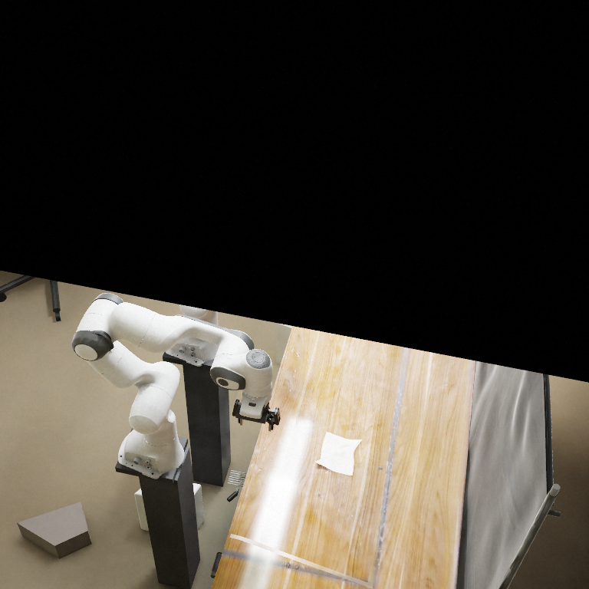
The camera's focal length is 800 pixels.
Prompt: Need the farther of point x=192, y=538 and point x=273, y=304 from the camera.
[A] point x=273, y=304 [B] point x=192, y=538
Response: [B]

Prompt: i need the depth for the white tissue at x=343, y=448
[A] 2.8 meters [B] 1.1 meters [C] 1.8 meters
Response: [A]

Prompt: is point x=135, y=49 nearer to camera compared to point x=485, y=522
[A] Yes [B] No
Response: [A]

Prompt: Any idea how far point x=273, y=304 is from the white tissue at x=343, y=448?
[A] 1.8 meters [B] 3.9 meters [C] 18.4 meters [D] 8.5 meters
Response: [A]

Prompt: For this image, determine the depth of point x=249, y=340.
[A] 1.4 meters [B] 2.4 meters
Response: [B]

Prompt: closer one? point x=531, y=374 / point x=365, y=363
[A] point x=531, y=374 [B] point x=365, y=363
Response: [A]

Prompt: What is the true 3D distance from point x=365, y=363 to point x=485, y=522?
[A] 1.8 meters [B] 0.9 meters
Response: [B]

